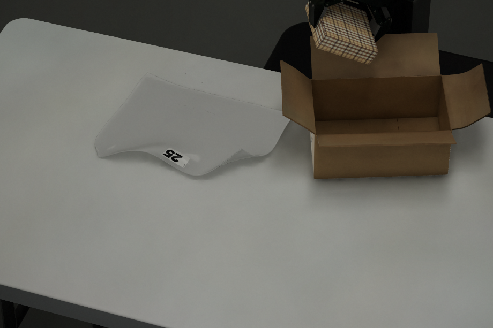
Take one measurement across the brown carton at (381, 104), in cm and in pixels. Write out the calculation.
Real size ≈ 33.1 cm
Opposite edges: (282, 108), (489, 101)
Size in the image = √((489 − 282)² + (108 − 101)²) = 207 px
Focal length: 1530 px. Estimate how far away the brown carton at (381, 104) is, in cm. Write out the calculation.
Depth = focal length × real size ÷ size in the image = 1530 × 33.1 ÷ 207 = 244.7 cm
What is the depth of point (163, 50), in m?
2.74
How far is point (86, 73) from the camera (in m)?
2.70
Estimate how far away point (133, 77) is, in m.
2.69
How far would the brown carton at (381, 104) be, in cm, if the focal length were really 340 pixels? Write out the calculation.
Depth = focal length × real size ÷ size in the image = 340 × 33.1 ÷ 207 = 54.4 cm
